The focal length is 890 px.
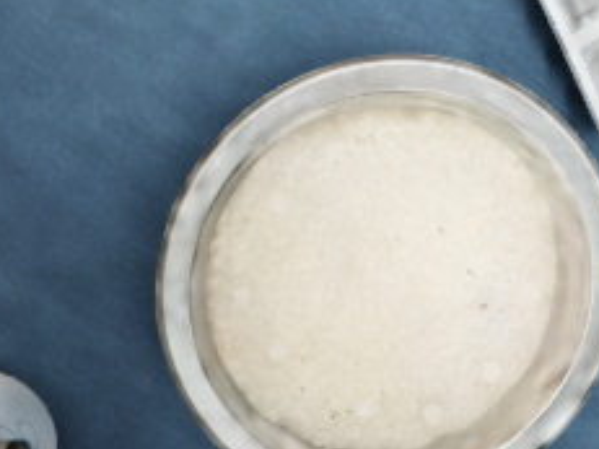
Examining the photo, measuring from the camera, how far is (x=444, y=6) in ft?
0.936

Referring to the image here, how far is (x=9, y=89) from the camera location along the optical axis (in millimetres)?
280

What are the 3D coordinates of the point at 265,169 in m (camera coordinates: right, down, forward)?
(-0.010, -0.016, 0.264)

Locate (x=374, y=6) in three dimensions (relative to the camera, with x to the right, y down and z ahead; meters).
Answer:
(0.023, -0.067, 0.284)

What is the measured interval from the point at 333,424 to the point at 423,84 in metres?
0.108

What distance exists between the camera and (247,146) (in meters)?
0.248

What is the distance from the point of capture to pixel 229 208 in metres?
0.265

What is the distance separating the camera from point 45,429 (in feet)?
0.927

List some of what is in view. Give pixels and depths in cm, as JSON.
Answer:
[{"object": "bowl", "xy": [390, 125], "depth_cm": 26.5}]

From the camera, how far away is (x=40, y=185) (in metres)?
0.285

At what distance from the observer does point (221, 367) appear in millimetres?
271

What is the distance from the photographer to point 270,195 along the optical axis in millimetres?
263
